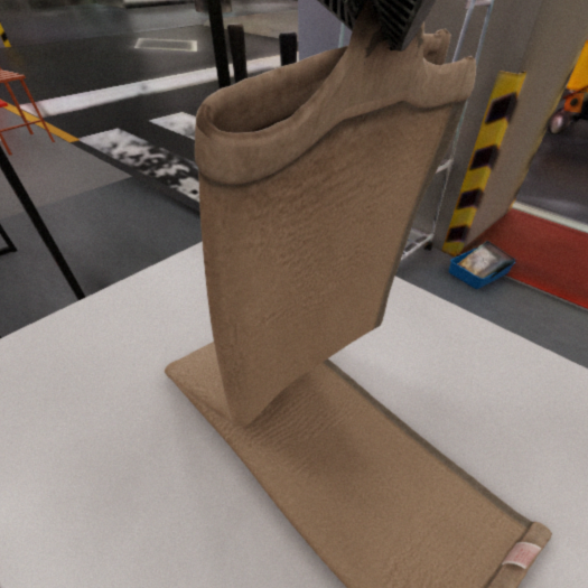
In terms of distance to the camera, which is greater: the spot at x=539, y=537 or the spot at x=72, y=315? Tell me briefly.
Looks like the spot at x=72, y=315.
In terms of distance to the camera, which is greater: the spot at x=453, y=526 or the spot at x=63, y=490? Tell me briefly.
Looks like the spot at x=63, y=490.
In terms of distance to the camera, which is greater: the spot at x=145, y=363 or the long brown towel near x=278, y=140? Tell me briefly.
Looks like the spot at x=145, y=363.
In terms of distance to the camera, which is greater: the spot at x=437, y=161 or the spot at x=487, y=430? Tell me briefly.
Looks like the spot at x=487, y=430.
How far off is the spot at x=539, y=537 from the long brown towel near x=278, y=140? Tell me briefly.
Roughly 35.7 centimeters in a straight line.
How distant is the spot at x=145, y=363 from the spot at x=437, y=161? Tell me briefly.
About 38.2 centimeters, straight-line.
